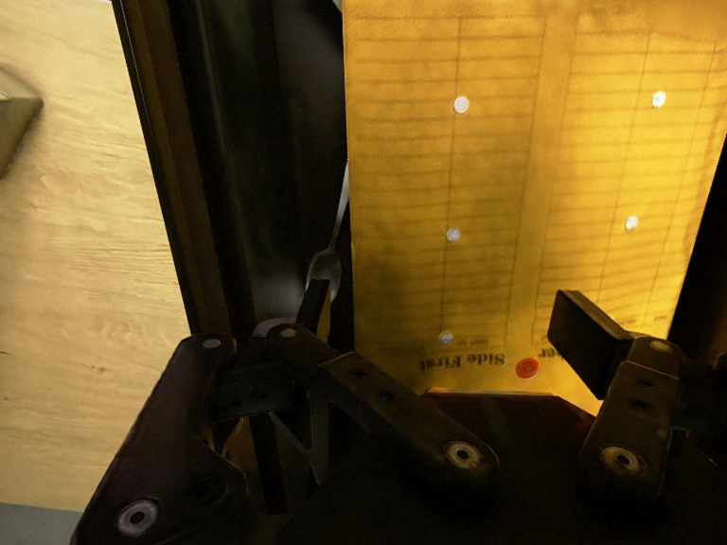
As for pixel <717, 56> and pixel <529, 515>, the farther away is pixel <717, 56>.
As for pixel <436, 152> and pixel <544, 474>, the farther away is pixel <436, 152>.
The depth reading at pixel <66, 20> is 0.352 m.
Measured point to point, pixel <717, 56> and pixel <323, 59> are 0.250 m apart.
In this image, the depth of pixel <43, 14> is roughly 0.350 m.
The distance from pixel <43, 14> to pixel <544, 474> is 0.485 m.
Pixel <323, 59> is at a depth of 0.310 m.
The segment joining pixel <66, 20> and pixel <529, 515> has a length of 0.475 m.
